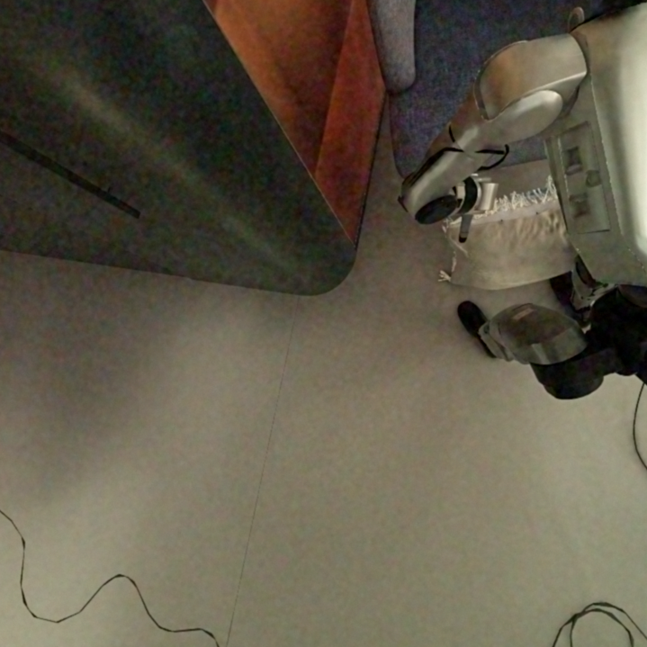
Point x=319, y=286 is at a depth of 1.4 meters.
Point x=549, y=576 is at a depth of 1.1 meters.
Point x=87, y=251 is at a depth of 1.4 meters.
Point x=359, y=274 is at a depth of 1.4 meters.
